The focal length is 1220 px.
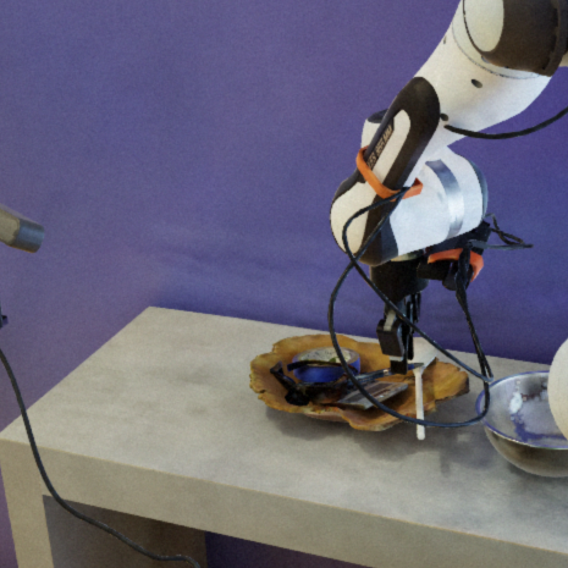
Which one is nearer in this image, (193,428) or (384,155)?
(384,155)

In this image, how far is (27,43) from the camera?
195.5 cm

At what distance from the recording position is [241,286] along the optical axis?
6.551 feet

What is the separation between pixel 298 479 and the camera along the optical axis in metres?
1.584

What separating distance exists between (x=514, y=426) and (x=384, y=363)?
0.767ft

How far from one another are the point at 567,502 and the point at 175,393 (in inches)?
23.69

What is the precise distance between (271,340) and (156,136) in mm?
371

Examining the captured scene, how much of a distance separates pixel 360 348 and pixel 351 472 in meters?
0.271

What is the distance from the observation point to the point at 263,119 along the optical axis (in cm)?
185.5

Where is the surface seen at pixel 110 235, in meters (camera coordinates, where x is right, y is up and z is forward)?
(-0.290, 0.082, 2.052)

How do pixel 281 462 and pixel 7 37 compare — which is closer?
pixel 281 462

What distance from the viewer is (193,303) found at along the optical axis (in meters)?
2.047

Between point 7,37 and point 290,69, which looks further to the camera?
point 7,37

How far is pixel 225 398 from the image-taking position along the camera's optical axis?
1.784m

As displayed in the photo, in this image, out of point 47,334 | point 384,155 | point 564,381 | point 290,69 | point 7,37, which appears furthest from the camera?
point 47,334

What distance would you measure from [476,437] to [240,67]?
65.1 cm

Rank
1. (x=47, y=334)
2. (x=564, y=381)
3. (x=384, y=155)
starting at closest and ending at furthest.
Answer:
(x=564, y=381) < (x=384, y=155) < (x=47, y=334)

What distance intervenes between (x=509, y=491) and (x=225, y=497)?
0.366 m

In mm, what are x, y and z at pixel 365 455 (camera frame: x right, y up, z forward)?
(109, -228, 1629)

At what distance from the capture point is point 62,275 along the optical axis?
2125mm

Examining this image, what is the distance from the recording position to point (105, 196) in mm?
2022

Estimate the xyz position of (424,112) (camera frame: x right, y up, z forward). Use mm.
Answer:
(137, 167, 1187)

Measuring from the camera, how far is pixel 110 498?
1.679 metres
